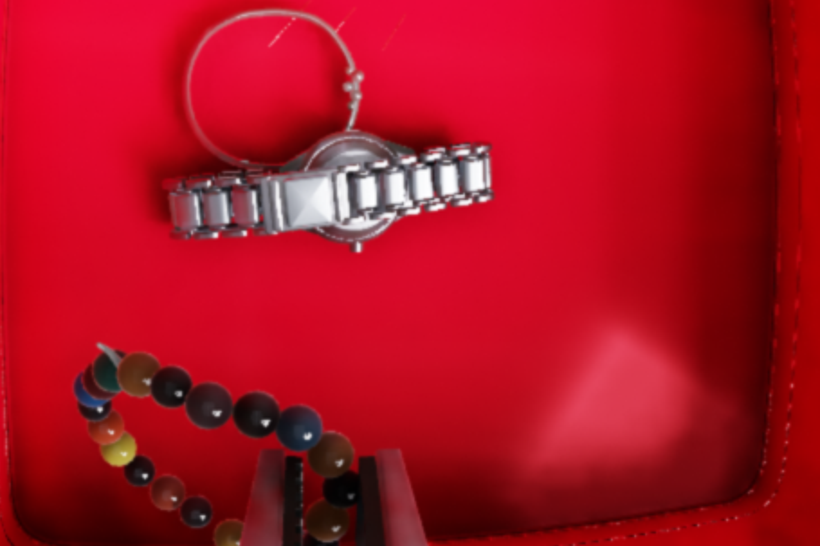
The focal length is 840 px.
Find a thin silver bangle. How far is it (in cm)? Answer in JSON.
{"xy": [202, 137], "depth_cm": 22.8}
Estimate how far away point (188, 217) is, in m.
0.222
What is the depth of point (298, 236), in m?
0.237
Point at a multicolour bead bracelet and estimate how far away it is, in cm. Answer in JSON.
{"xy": [215, 399], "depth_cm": 13.6}
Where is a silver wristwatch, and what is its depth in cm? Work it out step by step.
Location: (363, 168)
Edge pixels: (169, 191), (493, 191)
Span in the image = 493 - 169 = 324 px
Actual span ≈ 9.1 cm
Depth = focal length × actual span / span in the image = 840 × 9.1 / 324 = 23.6 cm
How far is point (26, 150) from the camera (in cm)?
23.0
